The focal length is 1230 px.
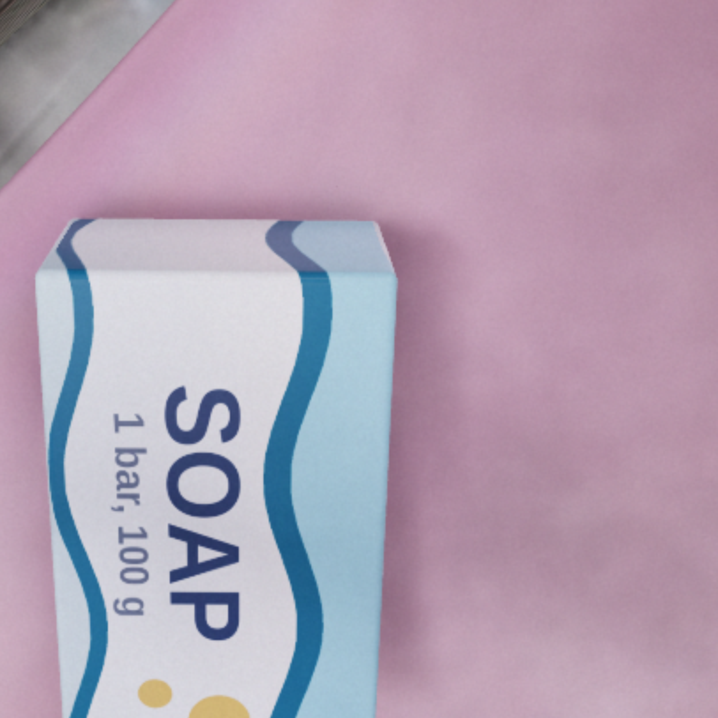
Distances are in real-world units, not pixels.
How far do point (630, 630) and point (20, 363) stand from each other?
135 millimetres

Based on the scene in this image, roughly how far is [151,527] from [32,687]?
74 millimetres

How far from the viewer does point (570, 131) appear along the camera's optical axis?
22.1 centimetres

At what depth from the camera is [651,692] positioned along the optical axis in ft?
0.864

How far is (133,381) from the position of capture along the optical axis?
0.632ft

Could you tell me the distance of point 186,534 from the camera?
202 mm

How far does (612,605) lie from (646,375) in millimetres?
50

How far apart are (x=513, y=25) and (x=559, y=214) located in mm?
35

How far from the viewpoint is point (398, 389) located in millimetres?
236

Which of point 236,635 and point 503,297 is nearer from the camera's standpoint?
point 236,635

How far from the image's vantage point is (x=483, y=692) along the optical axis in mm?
261

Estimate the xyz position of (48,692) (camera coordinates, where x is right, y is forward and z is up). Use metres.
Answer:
(-0.065, 0.254, -0.070)

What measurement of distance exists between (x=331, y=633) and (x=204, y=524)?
0.030m

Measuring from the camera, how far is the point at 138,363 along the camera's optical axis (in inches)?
7.55

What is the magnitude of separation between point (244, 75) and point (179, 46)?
1.2 cm

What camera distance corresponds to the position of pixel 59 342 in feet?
0.622

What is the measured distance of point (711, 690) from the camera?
0.264 m

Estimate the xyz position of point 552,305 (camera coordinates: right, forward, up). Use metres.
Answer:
(0.036, 0.232, 0.010)

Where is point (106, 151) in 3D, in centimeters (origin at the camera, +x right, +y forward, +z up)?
(-4.5, 21.6, 3.7)
